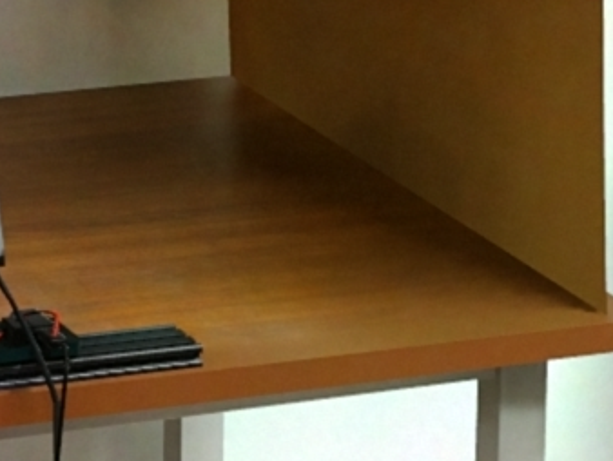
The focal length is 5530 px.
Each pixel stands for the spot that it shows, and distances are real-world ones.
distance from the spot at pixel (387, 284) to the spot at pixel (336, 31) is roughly 43 cm
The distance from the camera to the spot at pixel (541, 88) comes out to 451 cm.
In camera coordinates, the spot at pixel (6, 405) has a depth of 424 cm.
